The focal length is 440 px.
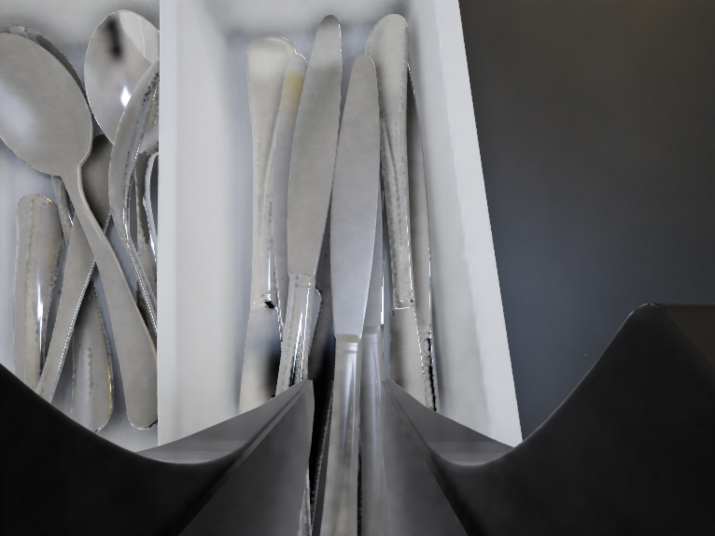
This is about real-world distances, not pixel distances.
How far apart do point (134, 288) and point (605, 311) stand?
183mm

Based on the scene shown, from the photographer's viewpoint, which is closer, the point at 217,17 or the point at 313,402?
the point at 313,402

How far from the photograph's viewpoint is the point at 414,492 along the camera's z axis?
6.8 centimetres

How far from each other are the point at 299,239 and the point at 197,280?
0.039 m

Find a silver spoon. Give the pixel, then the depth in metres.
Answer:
[132, 132], 0.142 metres

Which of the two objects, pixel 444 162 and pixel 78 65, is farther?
pixel 78 65

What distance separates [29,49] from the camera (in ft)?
0.555

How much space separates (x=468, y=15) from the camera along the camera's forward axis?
19.5cm

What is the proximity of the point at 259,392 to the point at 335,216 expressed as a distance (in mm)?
70

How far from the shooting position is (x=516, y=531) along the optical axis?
31mm

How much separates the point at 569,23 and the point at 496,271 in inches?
5.32

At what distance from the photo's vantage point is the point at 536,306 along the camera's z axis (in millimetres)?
173

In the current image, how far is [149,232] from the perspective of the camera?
0.172 meters

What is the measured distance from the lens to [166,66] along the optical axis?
14.5 cm

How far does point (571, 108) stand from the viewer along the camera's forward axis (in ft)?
0.613

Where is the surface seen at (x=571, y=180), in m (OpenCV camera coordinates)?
(0.088, -0.036, 0.181)

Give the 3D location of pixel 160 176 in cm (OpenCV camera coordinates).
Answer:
(-6.2, -2.9, 13.9)

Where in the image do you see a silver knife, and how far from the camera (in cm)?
(354, 239), 16.4 cm

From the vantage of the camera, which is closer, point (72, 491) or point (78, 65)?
point (72, 491)
